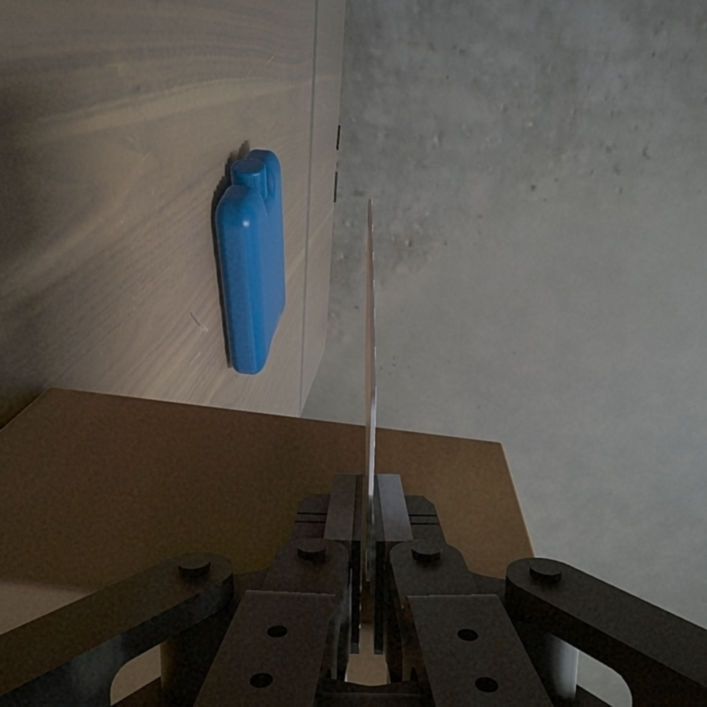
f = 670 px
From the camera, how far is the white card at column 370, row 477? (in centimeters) 12.7 cm
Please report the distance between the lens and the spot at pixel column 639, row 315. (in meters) 0.977 m
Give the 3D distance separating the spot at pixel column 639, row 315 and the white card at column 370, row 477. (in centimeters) 94.8 cm
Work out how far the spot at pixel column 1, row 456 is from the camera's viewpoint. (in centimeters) 18.3 cm
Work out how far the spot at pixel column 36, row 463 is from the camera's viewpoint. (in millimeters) 182 mm
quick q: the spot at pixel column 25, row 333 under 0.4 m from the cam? yes
